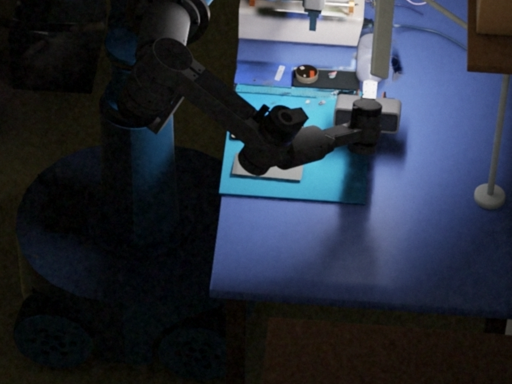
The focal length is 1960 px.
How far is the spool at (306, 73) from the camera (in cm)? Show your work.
Real span ≈ 5.0 cm
Opposite edges: (295, 73), (318, 73)
Apparent span = 318 - 295 = 23 px
Depth = focal length * real span / apparent span = 1960 * 5.0 / 23 = 426.1 cm
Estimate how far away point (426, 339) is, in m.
3.524
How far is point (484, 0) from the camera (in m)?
3.410
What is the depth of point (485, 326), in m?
3.911
